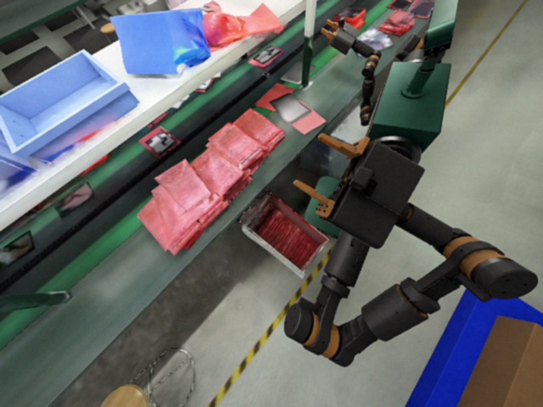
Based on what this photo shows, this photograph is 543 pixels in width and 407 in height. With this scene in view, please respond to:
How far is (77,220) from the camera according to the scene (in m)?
1.072

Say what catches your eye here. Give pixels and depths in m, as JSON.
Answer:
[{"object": "red plastic packaging", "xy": [237, 29], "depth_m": 0.765}, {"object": "flat red-pink packet", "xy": [142, 140], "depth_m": 1.282}, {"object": "pouch", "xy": [211, 173], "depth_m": 0.946}, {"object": "blue bin", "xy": [59, 91], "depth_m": 0.741}, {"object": "round stool", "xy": [136, 394], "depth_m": 0.940}]

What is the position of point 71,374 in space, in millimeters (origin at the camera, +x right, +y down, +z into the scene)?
(-896, 766, 755)

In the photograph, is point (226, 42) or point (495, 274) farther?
point (226, 42)

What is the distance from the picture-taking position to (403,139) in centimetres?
48.8

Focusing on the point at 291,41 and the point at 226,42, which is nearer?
the point at 226,42

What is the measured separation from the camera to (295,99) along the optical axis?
4.113ft

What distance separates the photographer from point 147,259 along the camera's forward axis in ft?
3.021

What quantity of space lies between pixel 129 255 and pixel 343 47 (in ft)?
5.030

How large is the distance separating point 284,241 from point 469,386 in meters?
1.404

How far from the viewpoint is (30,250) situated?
1.020 m

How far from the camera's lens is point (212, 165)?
964 mm

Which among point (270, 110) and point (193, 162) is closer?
point (193, 162)

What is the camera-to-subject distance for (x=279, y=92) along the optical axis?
1310mm

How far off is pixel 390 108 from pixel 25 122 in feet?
4.528

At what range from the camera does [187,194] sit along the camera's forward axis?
0.885 metres

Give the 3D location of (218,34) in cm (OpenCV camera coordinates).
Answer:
(-24.2, -77.3, 76.9)

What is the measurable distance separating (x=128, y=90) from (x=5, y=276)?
4.454 ft
